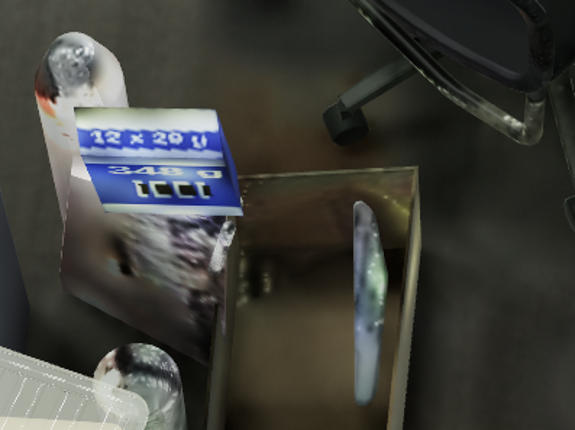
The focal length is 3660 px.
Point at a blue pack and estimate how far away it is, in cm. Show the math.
Pixel: (193, 165)
Endpoints: (82, 159), (234, 162)
Apparent span = sqrt((234 - 82)^2 + (162 - 159)^2) = 152 px
True span: about 19.5 cm
Depth = focal length * true span / apparent span = 3660 * 19.5 / 152 = 469.5 cm
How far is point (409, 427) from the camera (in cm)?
514.0
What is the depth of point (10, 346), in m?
5.124
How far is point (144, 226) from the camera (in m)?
4.912
